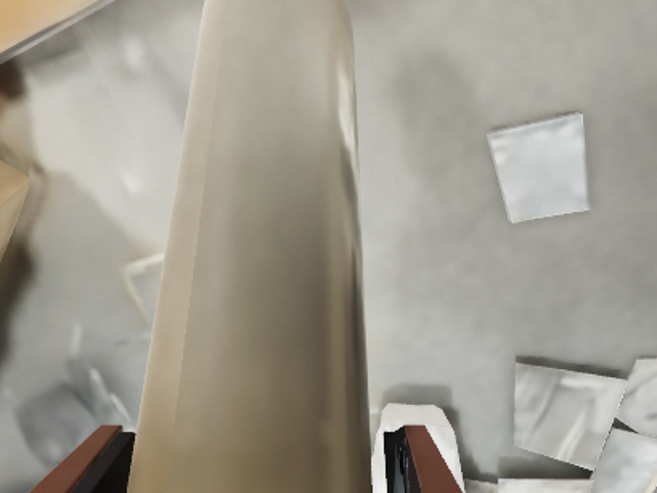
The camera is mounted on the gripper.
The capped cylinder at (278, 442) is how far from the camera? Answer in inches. 3.5 in
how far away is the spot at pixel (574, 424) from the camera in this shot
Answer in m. 0.408 m
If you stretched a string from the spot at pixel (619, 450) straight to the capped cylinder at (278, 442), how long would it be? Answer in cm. 41.1 cm
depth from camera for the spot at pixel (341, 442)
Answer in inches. 3.7 in
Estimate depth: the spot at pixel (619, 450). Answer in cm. 42.1 cm
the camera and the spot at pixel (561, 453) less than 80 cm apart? yep
